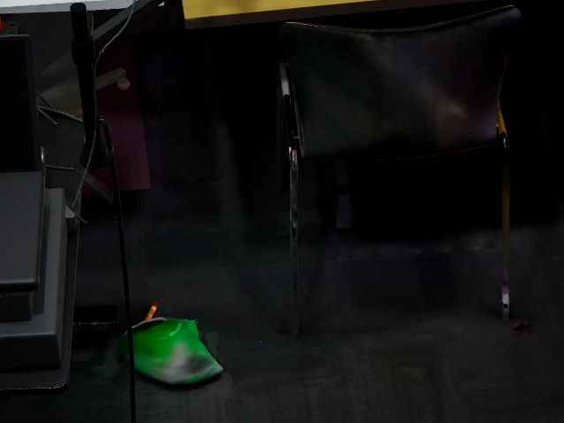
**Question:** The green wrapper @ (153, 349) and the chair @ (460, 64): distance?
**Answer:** 3.1 ft.

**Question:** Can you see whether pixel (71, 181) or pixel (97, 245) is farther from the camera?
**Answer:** Pixel (97, 245).

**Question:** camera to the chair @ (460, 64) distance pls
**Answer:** 13.8 ft.

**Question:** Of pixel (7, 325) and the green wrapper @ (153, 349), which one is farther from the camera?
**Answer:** The green wrapper @ (153, 349).

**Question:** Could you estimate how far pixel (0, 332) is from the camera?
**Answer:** 11.1 ft.

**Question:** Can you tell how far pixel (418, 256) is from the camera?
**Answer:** 15.8 ft.

